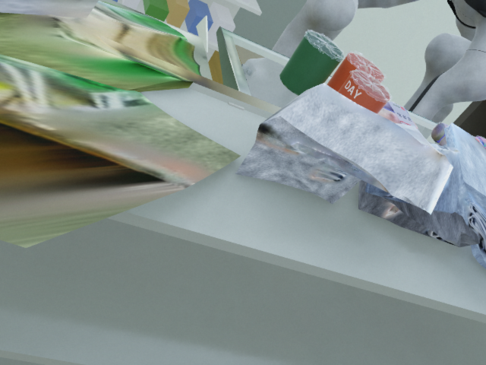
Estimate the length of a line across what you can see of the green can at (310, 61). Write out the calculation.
True size ≈ 11.2 cm
Edge pixels: (288, 88), (330, 39)
Apparent size = √((330 - 288)² + (88 - 39)²) = 65 px
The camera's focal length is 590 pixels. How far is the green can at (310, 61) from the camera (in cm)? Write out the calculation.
Distance from the camera = focal length × true size / apparent size = 590 × 11.2 / 65 = 101.7 cm
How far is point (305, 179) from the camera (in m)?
0.776
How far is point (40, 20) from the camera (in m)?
0.752
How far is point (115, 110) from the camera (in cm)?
69.5
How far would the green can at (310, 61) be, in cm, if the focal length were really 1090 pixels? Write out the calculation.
Distance from the camera = focal length × true size / apparent size = 1090 × 11.2 / 65 = 187.8 cm
